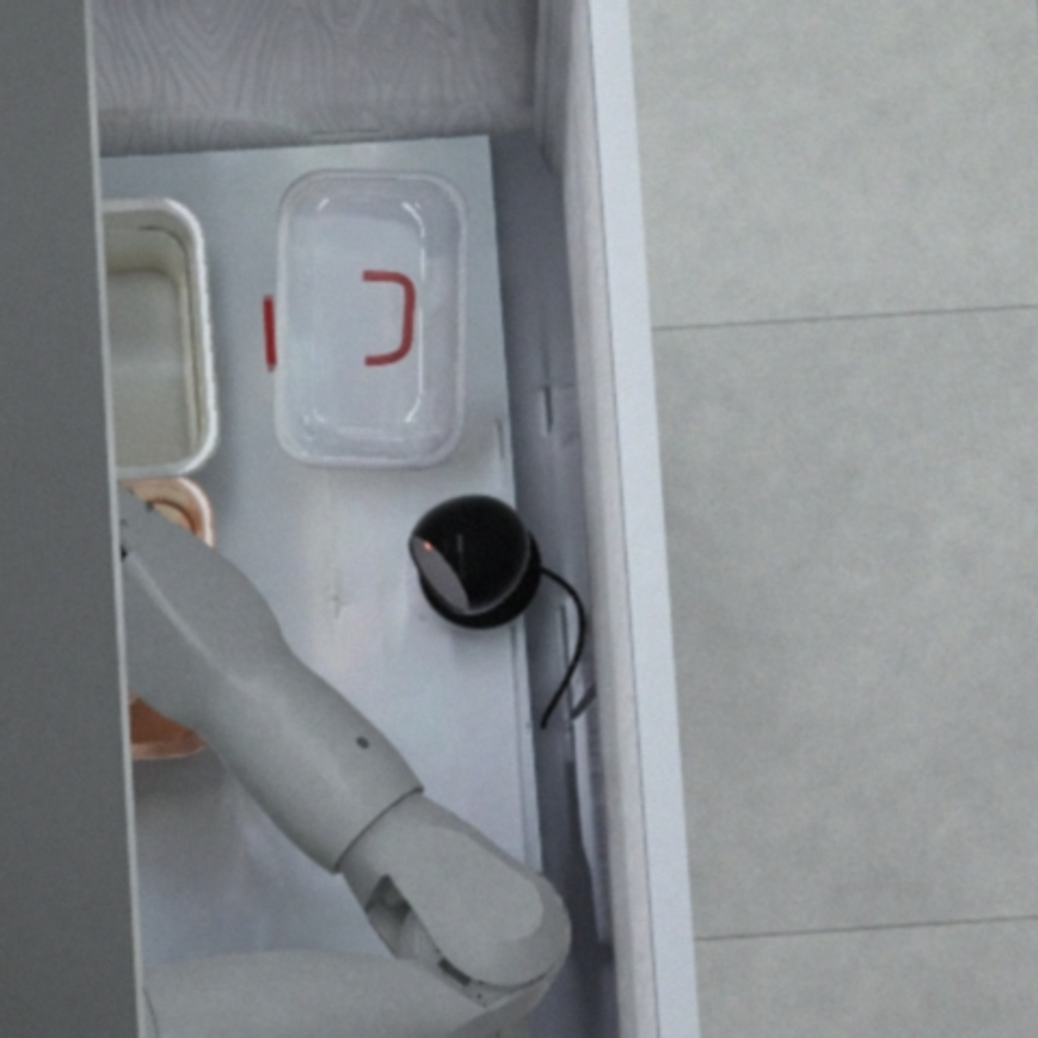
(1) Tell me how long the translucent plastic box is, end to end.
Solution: 0.25 m
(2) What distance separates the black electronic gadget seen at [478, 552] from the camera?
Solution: 4.38 m
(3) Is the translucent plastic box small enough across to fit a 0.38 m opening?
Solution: yep
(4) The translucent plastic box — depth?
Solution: 4.42 m
